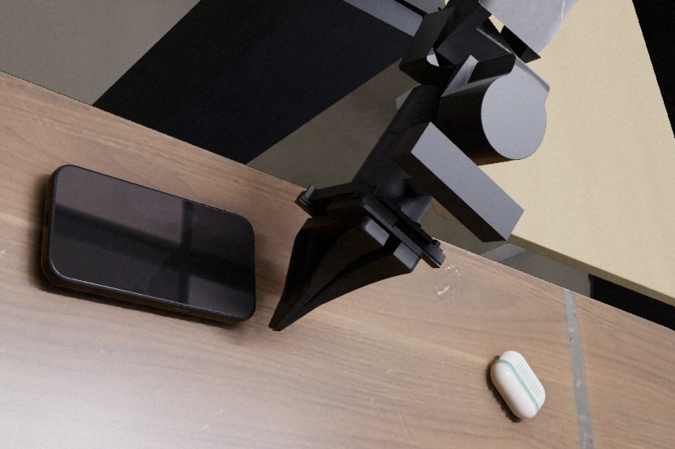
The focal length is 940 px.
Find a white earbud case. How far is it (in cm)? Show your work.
Location: (525, 386)
Edge pixels: (499, 357), (536, 413)
Size in pixels = sqrt((536 - 499)^2 + (413 - 357)^2) = 67 px
Real size ≈ 6.0 cm
Distance = focal length * real size / size in pixels = 940 * 6.0 / 67 = 84.2 cm
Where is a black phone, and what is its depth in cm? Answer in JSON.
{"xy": [204, 247], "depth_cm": 69.8}
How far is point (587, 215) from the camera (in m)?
1.55
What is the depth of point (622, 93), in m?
1.78
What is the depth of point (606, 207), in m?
1.60
